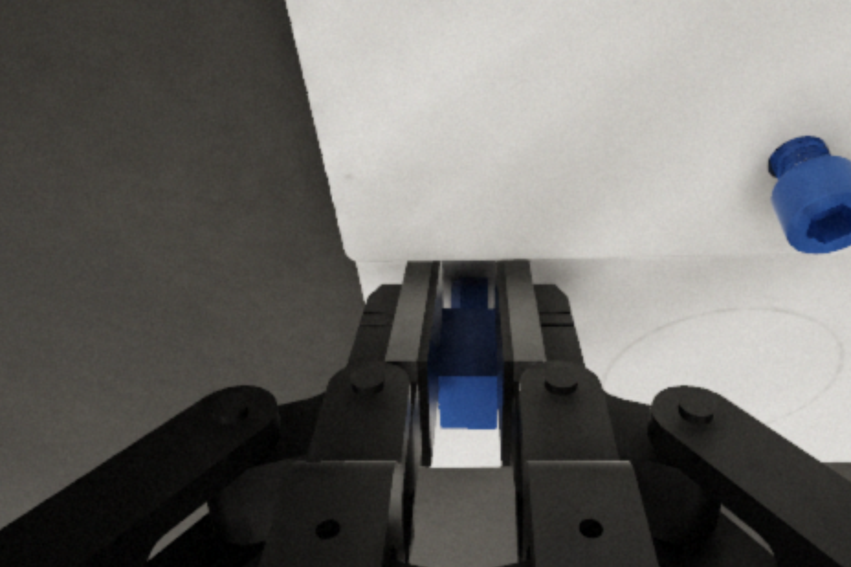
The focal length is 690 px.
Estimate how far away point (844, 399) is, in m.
0.19
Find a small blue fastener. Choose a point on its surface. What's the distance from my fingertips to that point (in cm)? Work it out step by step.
Where the fingertips would meet: pixel (467, 317), depth ≈ 13.8 cm
Small blue fastener: pixel (833, 211), depth ≈ 10.3 cm
Ahead = object depth - fingertip depth = 10.3 - 13.8 = -3.5 cm
Right of the fingertips ≈ 5.5 cm
Down from the fingertips ≈ -1.9 cm
Straight-line distance = √(ahead² + right² + down²) = √((-3.5)² + 5.5² + (-1.9)²) = 6.8 cm
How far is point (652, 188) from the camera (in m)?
0.11
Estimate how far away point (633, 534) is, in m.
0.07
